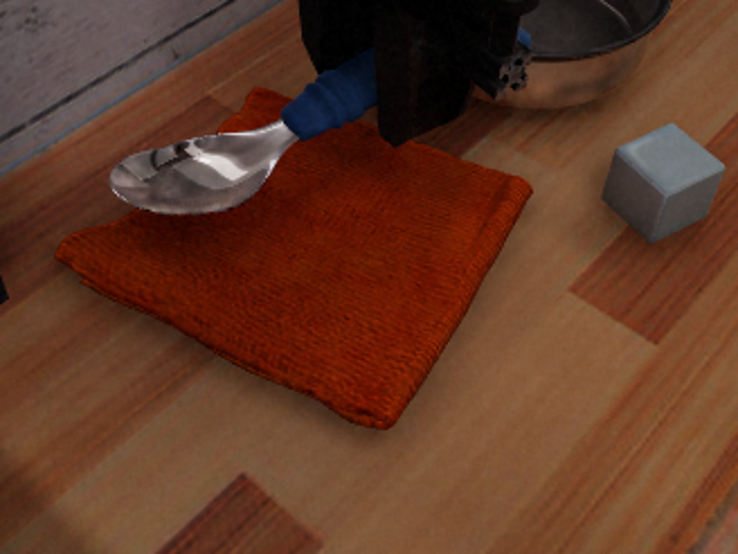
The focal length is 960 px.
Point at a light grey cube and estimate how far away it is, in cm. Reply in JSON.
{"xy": [671, 190], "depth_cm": 28.8}
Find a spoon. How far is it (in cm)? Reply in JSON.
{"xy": [194, 176], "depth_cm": 26.4}
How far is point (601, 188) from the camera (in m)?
0.32
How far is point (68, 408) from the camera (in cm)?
26.8
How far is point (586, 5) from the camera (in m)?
0.39
